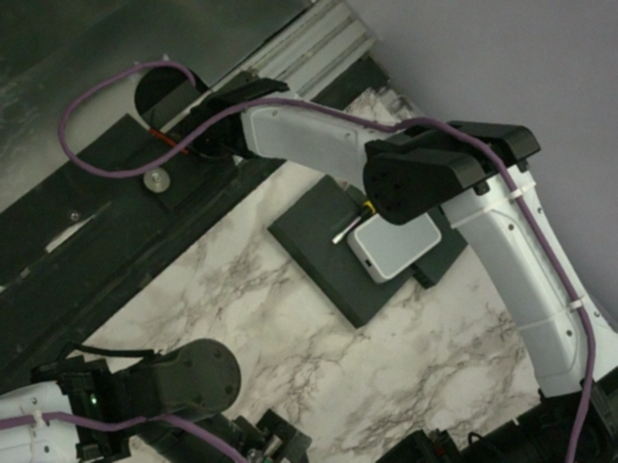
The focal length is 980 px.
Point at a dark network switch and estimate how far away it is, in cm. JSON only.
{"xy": [354, 284], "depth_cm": 113.3}
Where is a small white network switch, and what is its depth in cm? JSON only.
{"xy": [377, 247], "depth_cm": 113.5}
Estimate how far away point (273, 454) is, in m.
0.795
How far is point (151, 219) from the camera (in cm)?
108.2
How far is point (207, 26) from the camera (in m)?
1.187
